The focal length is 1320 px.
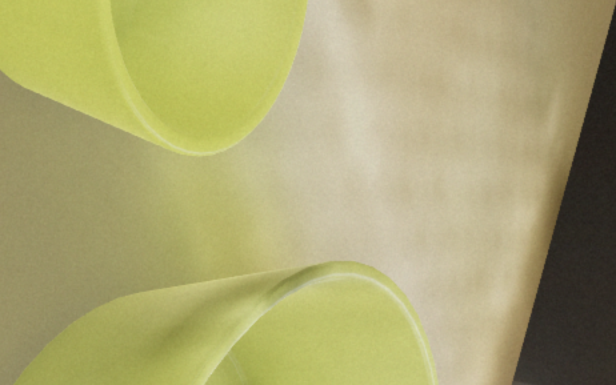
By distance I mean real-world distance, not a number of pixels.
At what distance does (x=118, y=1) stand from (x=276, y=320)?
66 mm

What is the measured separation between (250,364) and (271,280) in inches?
2.35

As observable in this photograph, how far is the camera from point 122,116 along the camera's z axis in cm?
17.7

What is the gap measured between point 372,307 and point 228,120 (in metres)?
0.054

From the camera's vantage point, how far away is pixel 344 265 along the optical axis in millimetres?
213

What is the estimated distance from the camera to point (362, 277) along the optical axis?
0.219 meters

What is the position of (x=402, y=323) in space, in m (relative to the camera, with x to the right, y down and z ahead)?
(0.017, 0.024, 0.239)

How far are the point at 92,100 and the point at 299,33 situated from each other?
0.138 feet

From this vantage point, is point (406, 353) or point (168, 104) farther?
point (406, 353)

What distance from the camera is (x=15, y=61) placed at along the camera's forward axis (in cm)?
18.5

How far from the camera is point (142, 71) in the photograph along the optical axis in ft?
0.679

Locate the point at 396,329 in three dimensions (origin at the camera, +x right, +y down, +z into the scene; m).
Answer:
(0.016, 0.025, 0.242)

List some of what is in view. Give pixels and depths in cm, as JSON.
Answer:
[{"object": "yellow-green cup", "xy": [172, 13], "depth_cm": 21.2}]

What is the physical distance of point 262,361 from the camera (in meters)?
0.255

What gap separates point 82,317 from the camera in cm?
21.5

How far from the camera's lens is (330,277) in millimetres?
210
